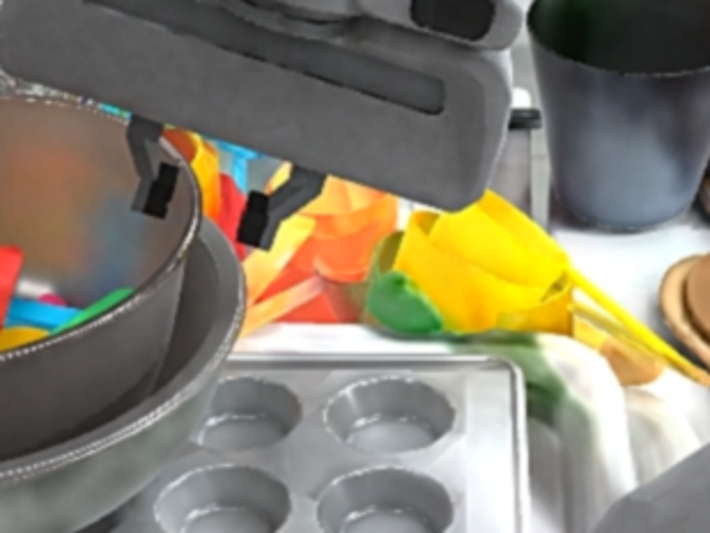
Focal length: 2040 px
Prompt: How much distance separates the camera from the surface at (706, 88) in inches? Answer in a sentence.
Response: I'd say 44.0in.

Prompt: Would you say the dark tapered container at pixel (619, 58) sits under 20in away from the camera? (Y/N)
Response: N

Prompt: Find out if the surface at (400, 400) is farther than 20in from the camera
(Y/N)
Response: Y

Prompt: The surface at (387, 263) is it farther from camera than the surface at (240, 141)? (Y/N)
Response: Y

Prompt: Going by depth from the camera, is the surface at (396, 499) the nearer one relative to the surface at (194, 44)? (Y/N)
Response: N

